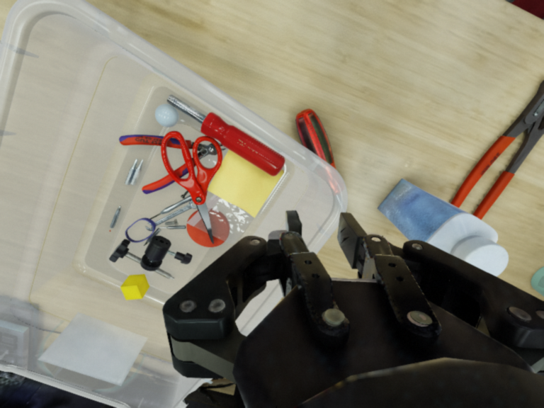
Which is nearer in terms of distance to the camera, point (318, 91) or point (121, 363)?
point (318, 91)

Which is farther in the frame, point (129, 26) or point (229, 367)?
point (129, 26)

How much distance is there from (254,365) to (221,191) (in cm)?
27.8

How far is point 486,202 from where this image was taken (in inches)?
13.17

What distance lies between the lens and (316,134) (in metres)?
0.281

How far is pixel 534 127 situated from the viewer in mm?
298

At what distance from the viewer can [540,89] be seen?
0.938 feet

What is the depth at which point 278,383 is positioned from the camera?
0.195ft

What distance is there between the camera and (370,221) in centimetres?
35.9

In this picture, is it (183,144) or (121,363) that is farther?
(121,363)

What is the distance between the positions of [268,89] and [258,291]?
25.0 centimetres

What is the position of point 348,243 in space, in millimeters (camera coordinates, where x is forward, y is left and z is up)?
(146, -46, -24)

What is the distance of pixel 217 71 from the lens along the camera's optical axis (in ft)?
0.939

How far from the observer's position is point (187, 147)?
0.976 feet

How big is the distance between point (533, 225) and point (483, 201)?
0.329 feet

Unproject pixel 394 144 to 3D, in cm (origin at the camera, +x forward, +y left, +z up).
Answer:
(31.6, -16.0, 7.8)

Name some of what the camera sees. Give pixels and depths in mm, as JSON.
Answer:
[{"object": "small yellow block", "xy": [131, 286], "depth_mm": 371}, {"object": "red handled pliers", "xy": [536, 114], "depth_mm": 288}, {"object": "red nut driver", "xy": [219, 133], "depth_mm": 285}, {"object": "small cutting pliers", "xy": [144, 141], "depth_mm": 303}]
